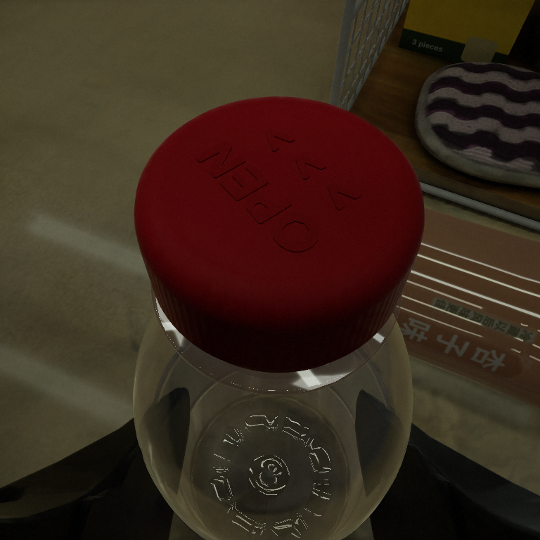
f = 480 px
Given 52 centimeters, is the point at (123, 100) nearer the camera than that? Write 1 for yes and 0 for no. 1
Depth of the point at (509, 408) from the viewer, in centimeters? The depth is 21.4 centimeters.
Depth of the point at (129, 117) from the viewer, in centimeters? Around 30.3 centimeters.
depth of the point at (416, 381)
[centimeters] I'd estimate 22.0 centimeters.
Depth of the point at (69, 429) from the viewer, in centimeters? Roughly 20.9 centimeters from the viewpoint.
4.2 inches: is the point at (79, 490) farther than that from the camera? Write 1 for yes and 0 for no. 0
